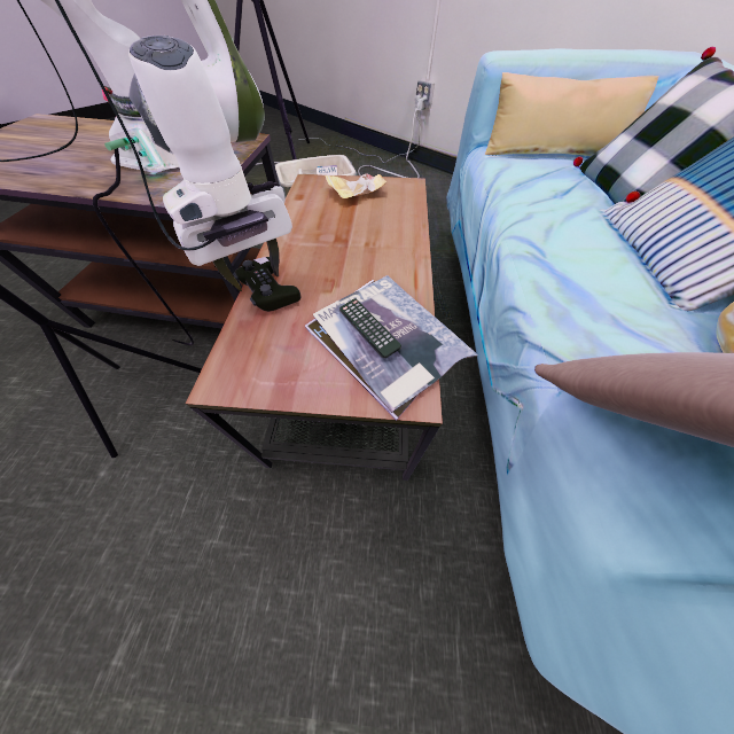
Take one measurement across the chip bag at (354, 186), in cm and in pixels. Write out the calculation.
Physical size ≈ 16.0 cm
Endpoints: (332, 187), (383, 185)
Size in the image = sqrt((383 - 332)^2 + (187 - 185)^2) = 51 px
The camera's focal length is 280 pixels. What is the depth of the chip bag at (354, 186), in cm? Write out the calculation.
Depth = focal length * physical size / size in the image = 280 * 16.0 / 51 = 87.8 cm
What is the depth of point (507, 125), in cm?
101.3
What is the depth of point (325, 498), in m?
0.828
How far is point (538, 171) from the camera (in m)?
1.012
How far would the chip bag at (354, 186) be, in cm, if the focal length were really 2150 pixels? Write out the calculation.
Depth = focal length * physical size / size in the image = 2150 * 16.0 / 51 = 674.5 cm
